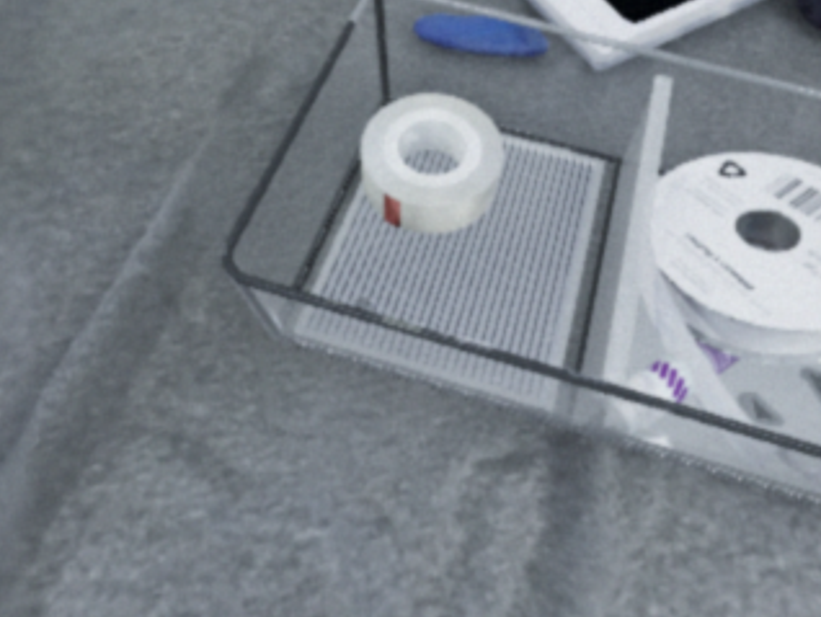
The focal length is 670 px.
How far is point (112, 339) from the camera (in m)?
0.224
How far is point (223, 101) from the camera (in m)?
0.282
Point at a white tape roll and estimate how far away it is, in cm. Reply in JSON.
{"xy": [396, 140], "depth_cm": 25.0}
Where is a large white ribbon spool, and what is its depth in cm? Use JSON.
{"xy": [734, 290], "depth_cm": 21.1}
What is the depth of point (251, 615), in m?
0.187
